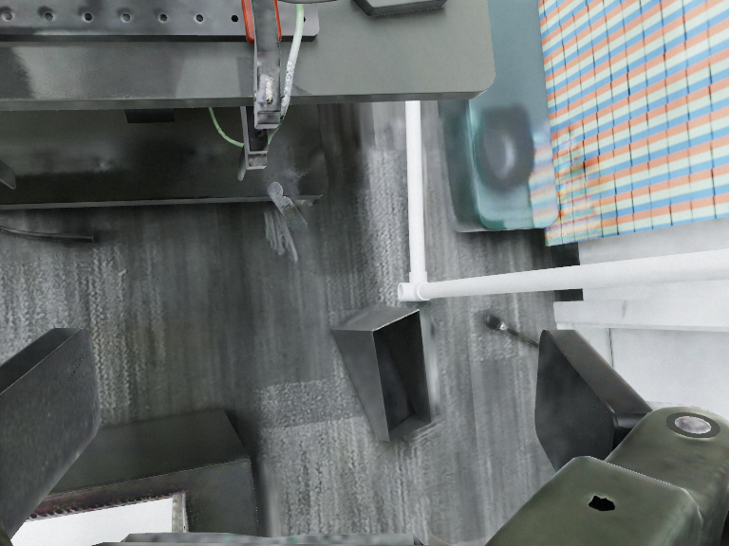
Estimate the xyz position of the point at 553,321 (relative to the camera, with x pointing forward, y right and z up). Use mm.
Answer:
(1567, 452, -117)

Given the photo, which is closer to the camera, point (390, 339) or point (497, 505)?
point (390, 339)

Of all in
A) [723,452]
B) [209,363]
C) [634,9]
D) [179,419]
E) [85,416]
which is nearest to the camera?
[723,452]

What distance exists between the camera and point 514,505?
1.509 metres

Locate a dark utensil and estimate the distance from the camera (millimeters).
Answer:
(489, 319), 1503 millimeters

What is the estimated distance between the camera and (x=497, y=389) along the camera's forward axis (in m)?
1.517

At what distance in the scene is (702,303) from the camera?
1119mm

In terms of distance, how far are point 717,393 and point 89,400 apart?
1.390m

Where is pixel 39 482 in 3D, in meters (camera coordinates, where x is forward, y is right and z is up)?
(0.105, -0.052, -0.034)

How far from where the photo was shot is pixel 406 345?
128.2 centimetres

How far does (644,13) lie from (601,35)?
0.115 m

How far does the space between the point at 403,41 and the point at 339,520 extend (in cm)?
112.7

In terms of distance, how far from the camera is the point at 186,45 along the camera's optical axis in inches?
19.21

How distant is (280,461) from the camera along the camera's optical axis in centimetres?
137.3

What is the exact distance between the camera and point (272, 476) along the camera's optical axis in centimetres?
136.7

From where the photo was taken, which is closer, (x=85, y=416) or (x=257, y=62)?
(x=85, y=416)

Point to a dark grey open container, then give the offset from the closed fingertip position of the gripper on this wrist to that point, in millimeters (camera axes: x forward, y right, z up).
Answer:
(365,342), offset (1061, 12, -111)

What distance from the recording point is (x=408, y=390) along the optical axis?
140.6 centimetres

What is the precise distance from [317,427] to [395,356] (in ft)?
0.732
